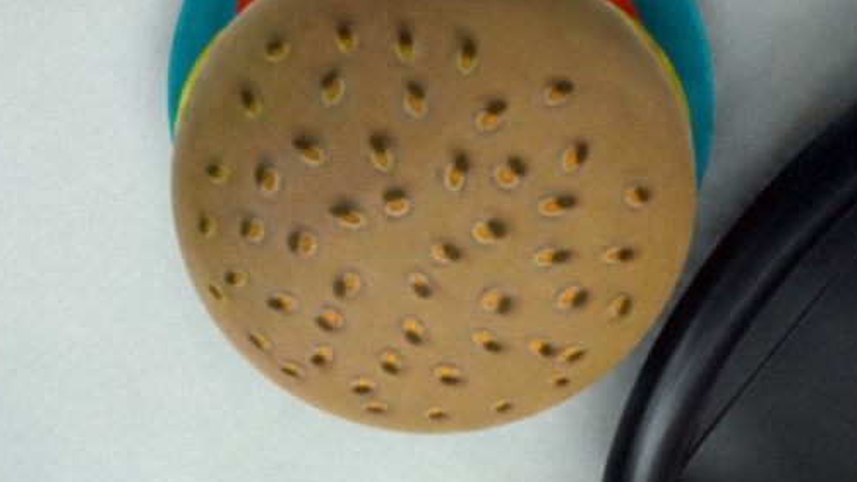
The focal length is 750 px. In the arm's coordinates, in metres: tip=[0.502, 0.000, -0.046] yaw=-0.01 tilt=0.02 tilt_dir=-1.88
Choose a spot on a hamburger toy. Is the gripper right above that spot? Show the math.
Hamburger toy: pixel (533, 162)
Where the gripper would land: (401, 306)
Error right in the image: about 0.015 m
Error up in the image: about 0.016 m
Image right, in the arm's axes = (cos(yaw), sin(yaw)) = (cos(-0.01), sin(-0.01)) = (1.000, -0.010)
Image up, in the arm's axes = (-sin(yaw), cos(yaw)) = (0.010, 1.000)
Move = error right * image right + error up * image up = 0.015 * (1.000, -0.010) + 0.016 * (0.010, 1.000) = (0.015, 0.016) m
Target = tip + move = (0.502, 0.000) + (0.015, 0.016) = (0.517, 0.016) m
Length of the move = sqrt(0.015^2 + 0.016^2) = 0.022 m
Lined up (within 0.02 m)? 0.022 >= 0.02, so no
